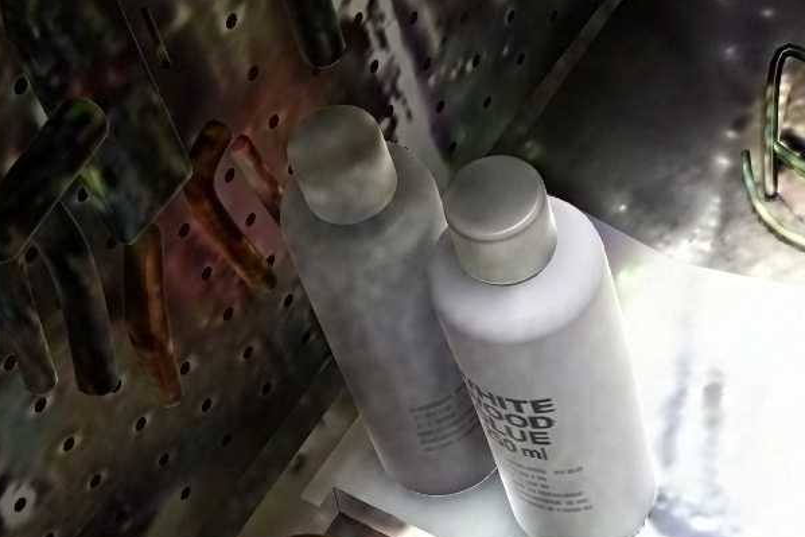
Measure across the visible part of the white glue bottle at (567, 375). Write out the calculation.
True span ≈ 5.1 cm
Edge pixels: (474, 404), (632, 356)
Span in the image = √((632 - 474)² + (404 - 356)²) = 165 px
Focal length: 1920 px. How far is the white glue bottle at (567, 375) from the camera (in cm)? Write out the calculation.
Distance = focal length × true span / span in the image = 1920 × 5.1 / 165 = 59.3 cm
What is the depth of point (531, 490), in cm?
62.3
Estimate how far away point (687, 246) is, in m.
0.718
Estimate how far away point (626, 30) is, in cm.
77.7
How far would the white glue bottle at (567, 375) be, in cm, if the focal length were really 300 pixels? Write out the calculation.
Distance = focal length × true span / span in the image = 300 × 5.1 / 165 = 9.3 cm
